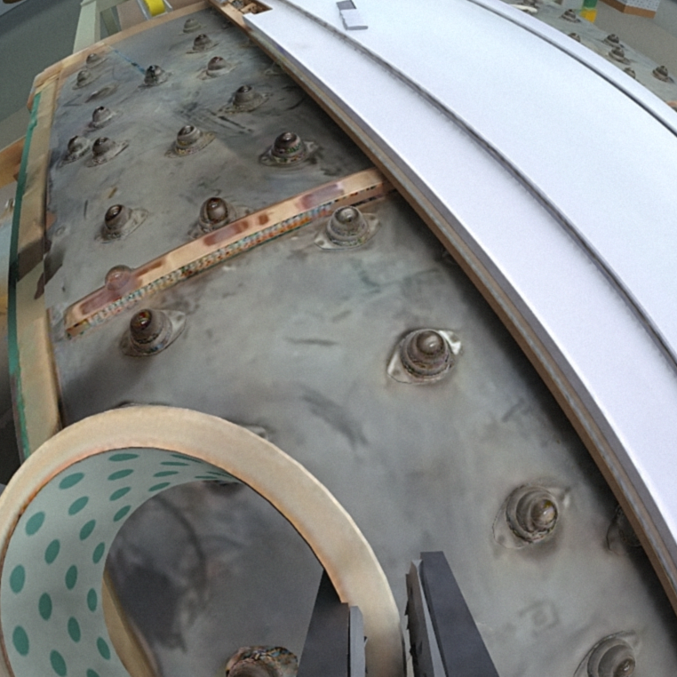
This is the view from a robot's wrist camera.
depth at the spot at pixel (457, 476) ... 19.0 cm.
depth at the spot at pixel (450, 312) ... 23.2 cm.
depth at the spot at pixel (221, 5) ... 44.8 cm.
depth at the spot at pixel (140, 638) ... 15.6 cm.
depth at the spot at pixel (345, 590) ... 5.9 cm.
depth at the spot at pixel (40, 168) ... 34.4 cm.
